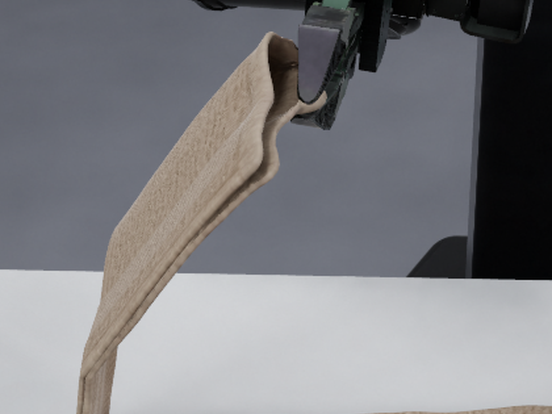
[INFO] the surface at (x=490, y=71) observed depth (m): 1.62
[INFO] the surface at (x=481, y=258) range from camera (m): 1.77
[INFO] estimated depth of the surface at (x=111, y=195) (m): 2.79
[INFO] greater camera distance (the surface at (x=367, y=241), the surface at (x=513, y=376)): surface at (x=367, y=241)
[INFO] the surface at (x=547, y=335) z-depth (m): 1.20
